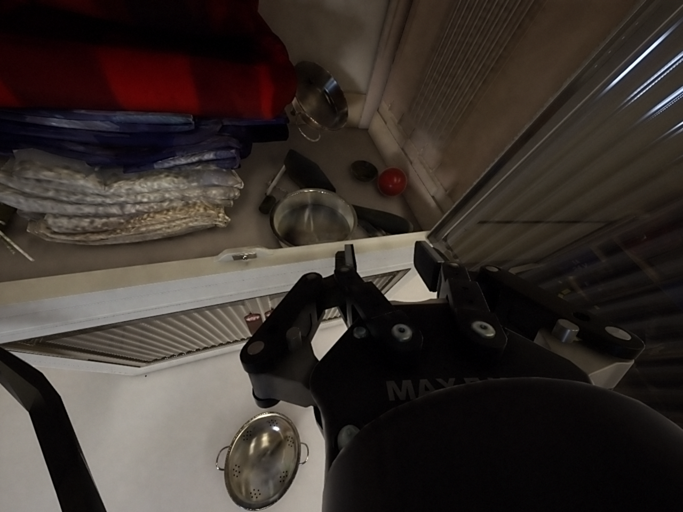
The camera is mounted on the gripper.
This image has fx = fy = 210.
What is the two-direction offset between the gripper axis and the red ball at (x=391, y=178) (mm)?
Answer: 38 to the right, 42 up
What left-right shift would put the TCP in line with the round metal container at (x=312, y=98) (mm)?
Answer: 66 to the left
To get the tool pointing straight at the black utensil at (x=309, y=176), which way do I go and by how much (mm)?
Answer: 69 to the left, 46 up
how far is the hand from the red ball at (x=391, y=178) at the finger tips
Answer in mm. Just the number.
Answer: 156
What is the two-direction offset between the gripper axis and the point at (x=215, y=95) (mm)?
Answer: 115 to the left, 106 up
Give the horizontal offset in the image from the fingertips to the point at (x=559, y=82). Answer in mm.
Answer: 123 to the right
